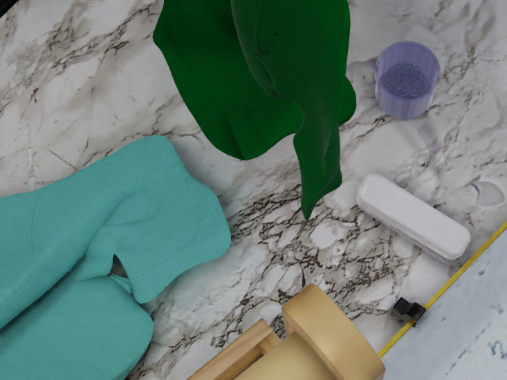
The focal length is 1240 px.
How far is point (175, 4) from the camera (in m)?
0.998
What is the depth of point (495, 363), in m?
0.994
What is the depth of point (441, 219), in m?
1.060
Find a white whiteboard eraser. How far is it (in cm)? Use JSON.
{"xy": [371, 193], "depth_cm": 106.7}
